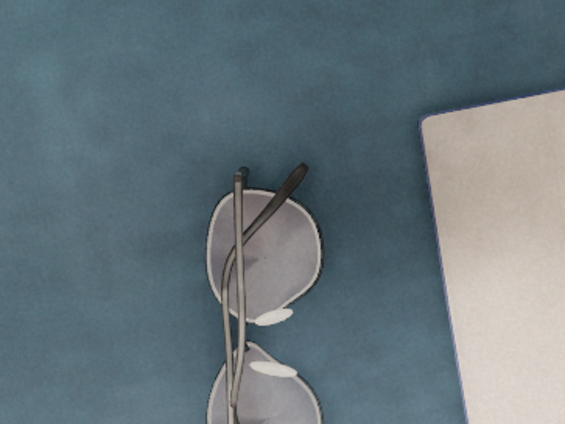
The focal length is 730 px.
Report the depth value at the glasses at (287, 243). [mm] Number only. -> 288
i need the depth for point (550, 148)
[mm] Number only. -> 285
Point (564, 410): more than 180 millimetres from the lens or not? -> Yes
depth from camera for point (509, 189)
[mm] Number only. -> 284
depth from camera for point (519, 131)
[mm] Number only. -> 284
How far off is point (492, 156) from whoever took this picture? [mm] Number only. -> 284
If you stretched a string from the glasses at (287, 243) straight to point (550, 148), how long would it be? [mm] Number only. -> 108
